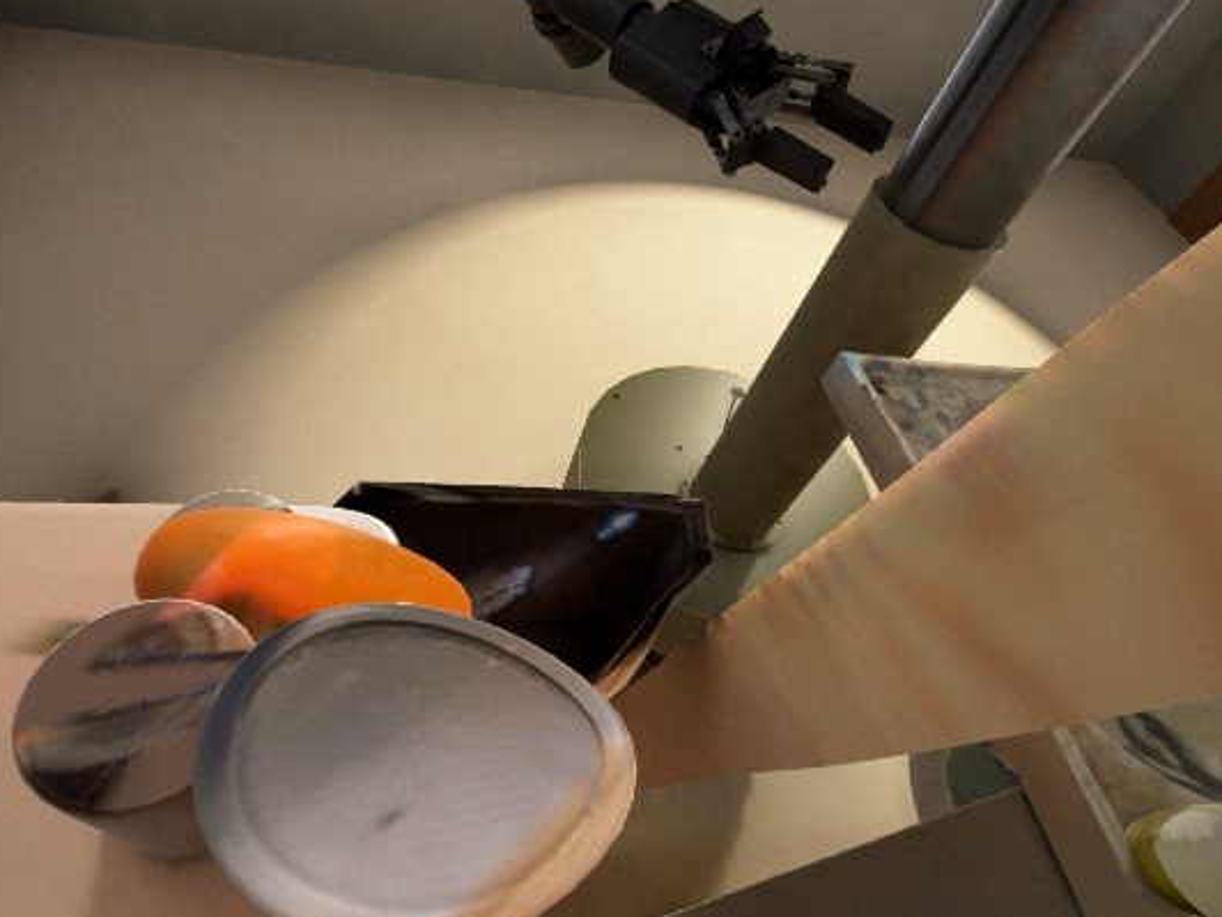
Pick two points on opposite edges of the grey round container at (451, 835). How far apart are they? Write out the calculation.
Actual size ≈ 12.5 cm
Edges: (209, 703), (599, 860)
Apparent size = √((599 − 209)² + (860 − 703)²) = 420 px
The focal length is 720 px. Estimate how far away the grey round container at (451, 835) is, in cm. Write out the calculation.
Depth = focal length × actual size / apparent size = 720 × 12.5 / 420 = 21.4 cm
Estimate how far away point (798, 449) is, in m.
1.038
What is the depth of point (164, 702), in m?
0.323
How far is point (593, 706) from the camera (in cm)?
23.9
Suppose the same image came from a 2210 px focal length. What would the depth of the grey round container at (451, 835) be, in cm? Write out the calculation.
Depth = focal length × actual size / apparent size = 2210 × 12.5 / 420 = 65.8 cm
